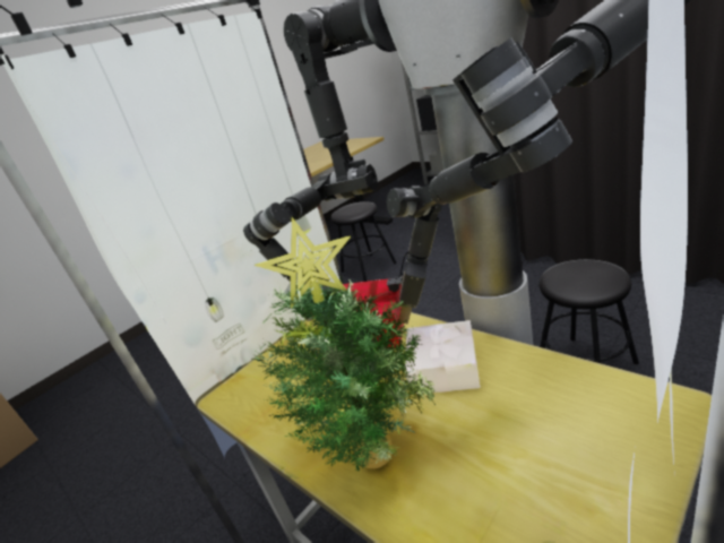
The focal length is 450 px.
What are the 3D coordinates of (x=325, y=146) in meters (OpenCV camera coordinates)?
(-0.100, -0.338, 1.228)

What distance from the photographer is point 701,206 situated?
6.751 feet

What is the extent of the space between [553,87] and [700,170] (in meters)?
1.88

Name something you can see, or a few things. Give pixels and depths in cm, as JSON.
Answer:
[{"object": "gold star ornament", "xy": [307, 266], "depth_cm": 70.8}]

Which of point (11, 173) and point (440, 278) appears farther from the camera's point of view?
point (440, 278)

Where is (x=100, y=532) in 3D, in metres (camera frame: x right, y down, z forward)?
(-1.065, 1.060, 1.845)

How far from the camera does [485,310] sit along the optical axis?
1.18 meters

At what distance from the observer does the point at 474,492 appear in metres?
0.80

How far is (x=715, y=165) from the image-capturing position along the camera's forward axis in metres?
1.98

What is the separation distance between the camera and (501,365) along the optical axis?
1.06 m

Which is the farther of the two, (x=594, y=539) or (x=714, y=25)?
(x=714, y=25)

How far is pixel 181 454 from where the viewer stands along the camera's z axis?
1257 millimetres

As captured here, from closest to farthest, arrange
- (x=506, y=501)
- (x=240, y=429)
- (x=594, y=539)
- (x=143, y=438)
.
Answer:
1. (x=594, y=539)
2. (x=506, y=501)
3. (x=240, y=429)
4. (x=143, y=438)

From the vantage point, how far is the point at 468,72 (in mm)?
580

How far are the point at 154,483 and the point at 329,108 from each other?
1.80 m

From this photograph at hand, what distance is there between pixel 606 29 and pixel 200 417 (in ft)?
7.62

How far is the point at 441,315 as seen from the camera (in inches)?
101.65

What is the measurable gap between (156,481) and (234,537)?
776 mm
